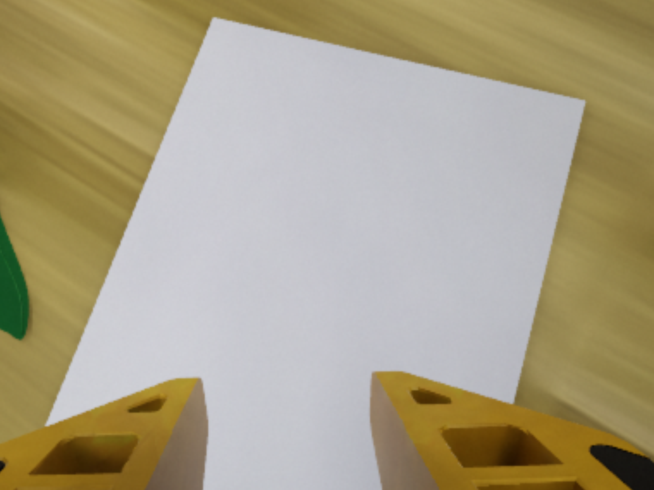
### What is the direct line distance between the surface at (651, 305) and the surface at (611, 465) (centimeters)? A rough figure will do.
25 centimetres

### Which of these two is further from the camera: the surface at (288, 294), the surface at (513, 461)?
the surface at (288, 294)

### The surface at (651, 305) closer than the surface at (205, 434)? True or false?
false

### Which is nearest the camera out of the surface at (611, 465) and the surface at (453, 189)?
the surface at (611, 465)

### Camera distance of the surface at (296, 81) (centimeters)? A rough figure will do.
31 centimetres

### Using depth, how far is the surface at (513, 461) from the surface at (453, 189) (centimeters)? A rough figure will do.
23 centimetres

